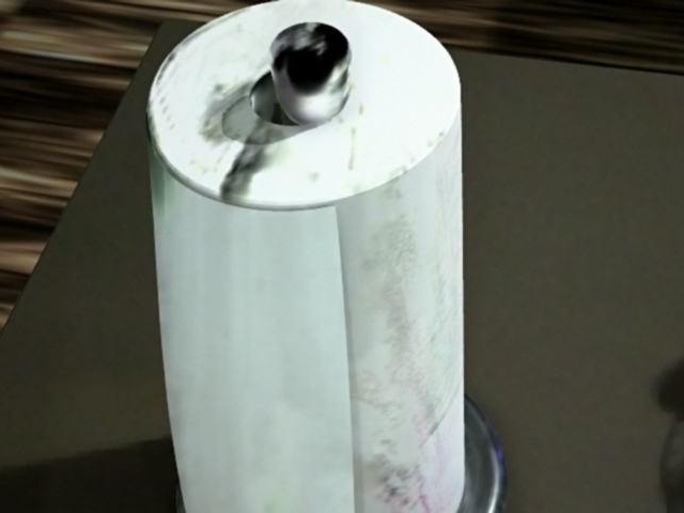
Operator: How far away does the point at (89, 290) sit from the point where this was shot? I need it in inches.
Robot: Around 42.8 in.
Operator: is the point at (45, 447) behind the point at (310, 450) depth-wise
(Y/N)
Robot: Y.
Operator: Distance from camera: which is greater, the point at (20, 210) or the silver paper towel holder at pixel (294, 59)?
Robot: The point at (20, 210).
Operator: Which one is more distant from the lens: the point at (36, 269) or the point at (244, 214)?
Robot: The point at (36, 269).
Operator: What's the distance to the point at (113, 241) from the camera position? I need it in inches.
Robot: Around 43.9 in.
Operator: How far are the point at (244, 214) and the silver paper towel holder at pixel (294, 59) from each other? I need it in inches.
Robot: Around 2.7 in.
